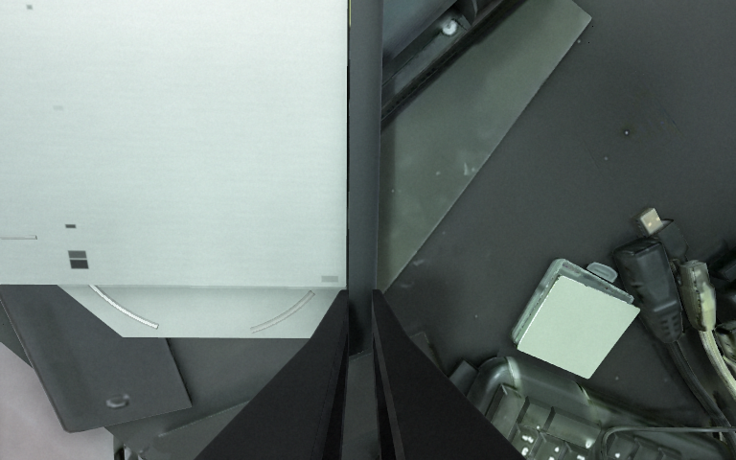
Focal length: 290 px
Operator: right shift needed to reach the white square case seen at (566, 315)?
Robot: yes
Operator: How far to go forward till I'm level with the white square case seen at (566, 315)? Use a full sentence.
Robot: Depth-wise, along the approach, the white square case seen at (566, 315) lies in front of the fingers by 2 inches.
